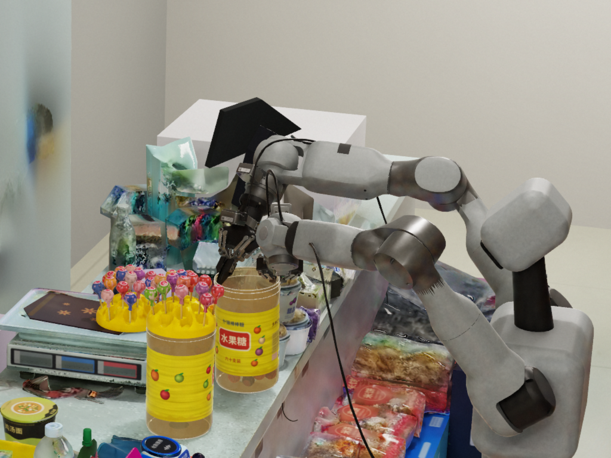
From the camera, how far is the yellow lollipop jar at (185, 396)? Roughly is fine. -> Around 3.6 metres
From the camera, how far is the yellow lollipop holder at (117, 318)? Roughly is fine. -> Around 3.8 metres
From the camera, how far is the dark flat rectangular slab at (79, 315)? Roughly is fine. -> Around 3.9 metres
From the camera, how far is the weighing scale at (27, 324)? Roughly is fine. -> Around 3.9 metres
